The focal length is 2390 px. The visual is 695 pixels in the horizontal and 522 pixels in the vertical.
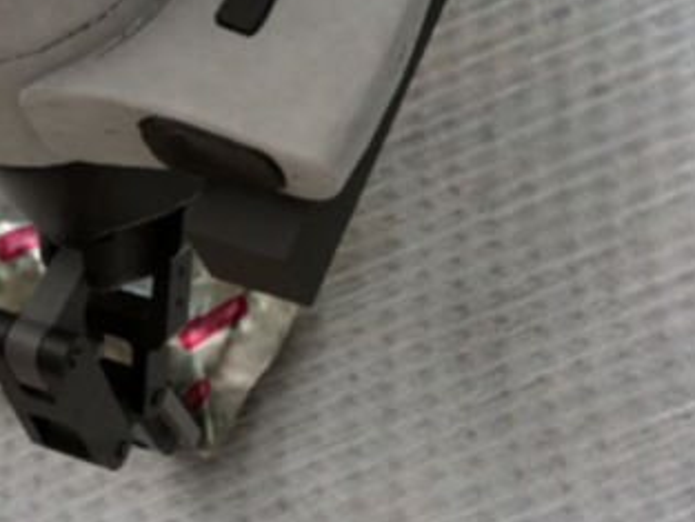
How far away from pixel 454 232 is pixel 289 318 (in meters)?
0.05

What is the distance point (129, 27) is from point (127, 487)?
233 mm

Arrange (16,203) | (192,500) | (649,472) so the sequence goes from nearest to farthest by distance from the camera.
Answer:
(16,203)
(649,472)
(192,500)

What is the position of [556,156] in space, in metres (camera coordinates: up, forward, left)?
(0.030, 0.696, -0.061)

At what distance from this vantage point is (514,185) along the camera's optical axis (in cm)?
69.7

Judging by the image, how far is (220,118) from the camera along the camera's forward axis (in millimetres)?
491

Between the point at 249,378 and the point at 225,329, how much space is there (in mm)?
17

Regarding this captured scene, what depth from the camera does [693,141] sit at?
0.68m

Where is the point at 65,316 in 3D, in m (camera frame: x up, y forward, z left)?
(-0.014, 0.585, 0.069)

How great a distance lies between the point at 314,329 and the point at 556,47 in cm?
11.1

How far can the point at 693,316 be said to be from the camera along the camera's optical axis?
656 mm

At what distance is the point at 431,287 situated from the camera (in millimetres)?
691

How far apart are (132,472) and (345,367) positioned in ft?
0.23

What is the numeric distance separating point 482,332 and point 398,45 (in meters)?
0.19

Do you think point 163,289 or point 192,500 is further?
point 192,500

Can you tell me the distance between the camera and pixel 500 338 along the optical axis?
0.68 m

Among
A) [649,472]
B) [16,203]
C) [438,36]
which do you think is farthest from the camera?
[438,36]

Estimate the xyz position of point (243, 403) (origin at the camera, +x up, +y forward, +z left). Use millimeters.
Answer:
(-41, 696, 30)

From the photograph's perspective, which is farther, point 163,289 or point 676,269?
point 676,269

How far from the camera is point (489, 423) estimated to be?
26.11 inches

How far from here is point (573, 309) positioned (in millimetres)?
670

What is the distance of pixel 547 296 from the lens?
0.68m

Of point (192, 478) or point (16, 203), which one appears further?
point (192, 478)
